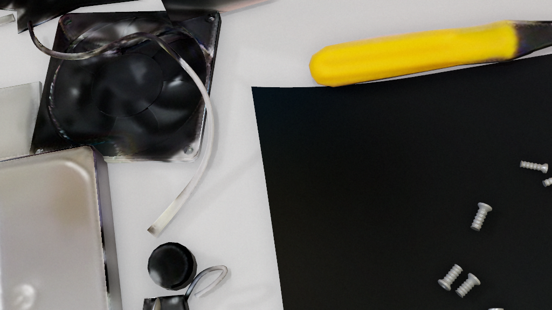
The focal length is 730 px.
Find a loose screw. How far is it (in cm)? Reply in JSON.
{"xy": [446, 284], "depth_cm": 31.6}
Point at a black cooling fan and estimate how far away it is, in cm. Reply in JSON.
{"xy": [128, 80], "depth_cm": 35.6}
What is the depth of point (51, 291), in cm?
31.5
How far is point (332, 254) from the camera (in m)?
0.319
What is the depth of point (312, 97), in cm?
34.1
